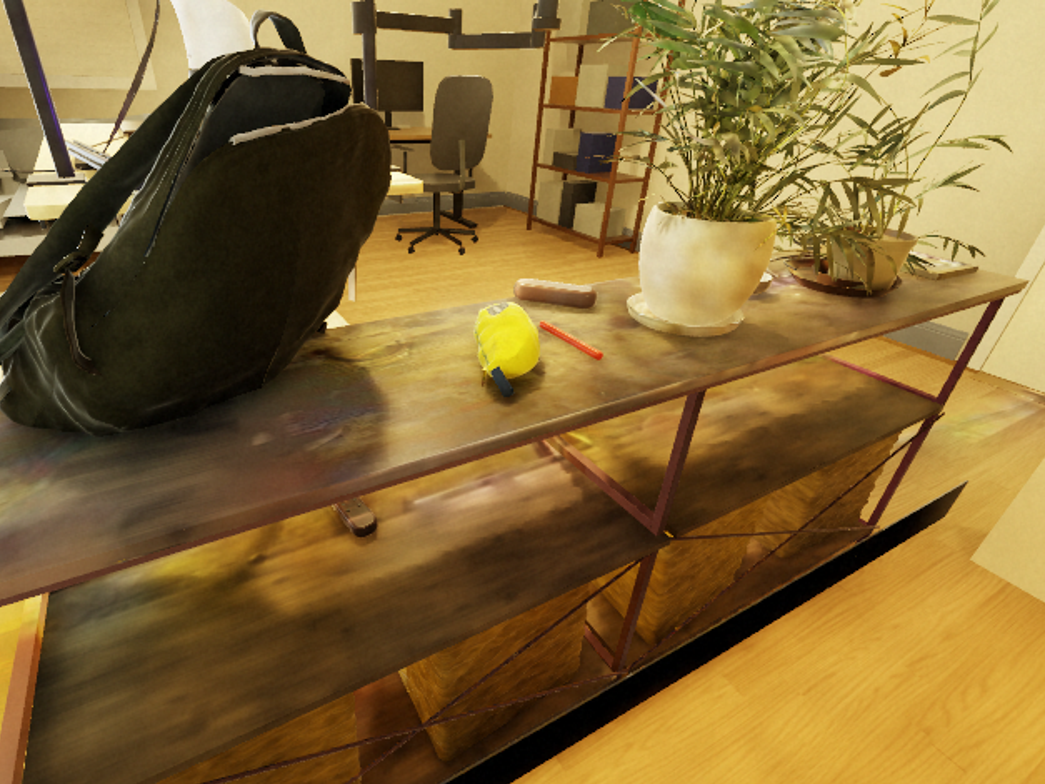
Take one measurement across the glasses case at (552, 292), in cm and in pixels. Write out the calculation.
Real size ≈ 13.7 cm
Opposite edges: (513, 287), (596, 299)
Size in pixels = √((596 − 513)² + (299 − 287)²) = 84 px
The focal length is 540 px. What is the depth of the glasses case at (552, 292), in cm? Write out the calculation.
Depth = focal length × real size / size in pixels = 540 × 13.7 / 84 = 88.1 cm
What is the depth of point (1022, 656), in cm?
121.7
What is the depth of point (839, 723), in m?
1.08
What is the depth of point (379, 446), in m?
0.54
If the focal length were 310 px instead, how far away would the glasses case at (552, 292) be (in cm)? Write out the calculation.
Depth = focal length × real size / size in pixels = 310 × 13.7 / 84 = 50.6 cm
